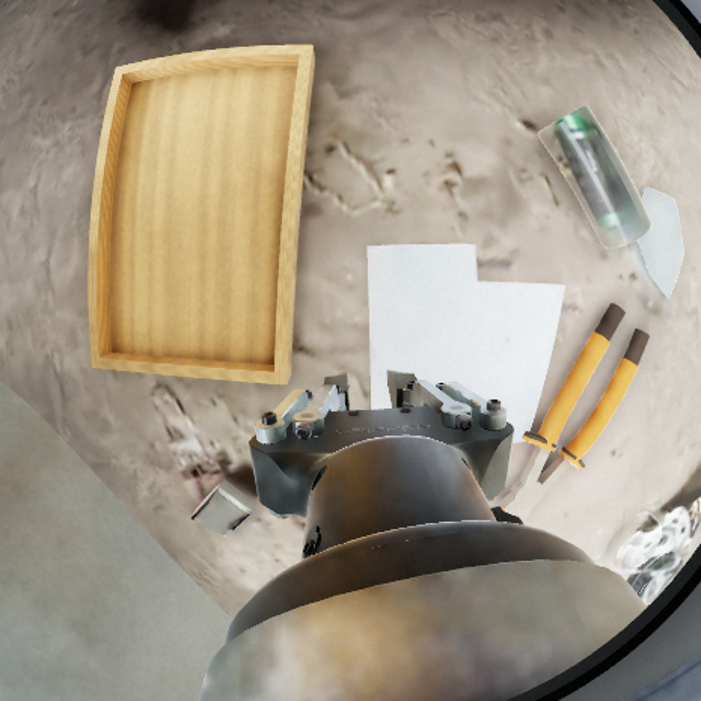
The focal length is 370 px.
[request] Estimate the distance that separates the small grey block at <231, 504> and the orange handled pliers at <525, 492>. (in centimeters) Tell me briefly.
[reply] roughly 23.7 cm
[request] Does the small grey block at <231, 504> sit beyond the 50 cm mark from the camera? Answer yes or no.
[reply] No.
[request] How far away does the translucent cylinder at <599, 162> sit from the point where this was shot? (in centimeters) Answer in a sentence.
[reply] I'd say 19.2 cm.
[request] how far away is the translucent cylinder at <599, 162> from the wooden tray wall at <156, 65>
(in centimeters) Tell me briefly.
[reply] Best guess: 31.6 cm.
[request] is the orange handled pliers at <525, 492> closer than 10 cm to the camera
Answer yes or no.
[reply] No.
[request] In this picture, how far from the camera is point <79, 635>? (in centimeters) Answer in a sentence.
[reply] It's 10.9 cm away.
[request] Is point <422, 260> nearer the camera than point <398, 471> is? Answer yes or no.
[reply] No.
[request] closer to camera: the wooden tray wall at <156, 65> or point <115, 617>? Answer in a sentence.
[reply] I'd say point <115, 617>.
